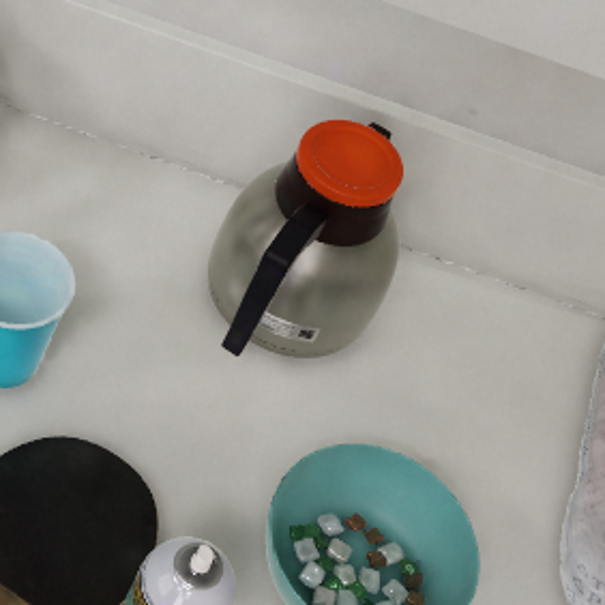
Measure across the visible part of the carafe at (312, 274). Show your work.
Actual size ~ 16.0 cm
Edge pixels: (218, 231), (381, 306)
Size in the image = sqrt((381 - 218)**2 + (306 - 231)**2) = 179 px
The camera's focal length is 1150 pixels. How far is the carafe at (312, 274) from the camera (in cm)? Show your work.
Distance = focal length * actual size / size in the image = 1150 * 16.0 / 179 = 102.8 cm
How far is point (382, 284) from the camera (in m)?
1.008
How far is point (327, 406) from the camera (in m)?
1.034
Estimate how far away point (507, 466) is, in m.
1.033
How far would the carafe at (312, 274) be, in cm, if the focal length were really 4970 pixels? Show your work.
Distance = focal length * actual size / size in the image = 4970 * 16.0 / 179 = 444.2 cm
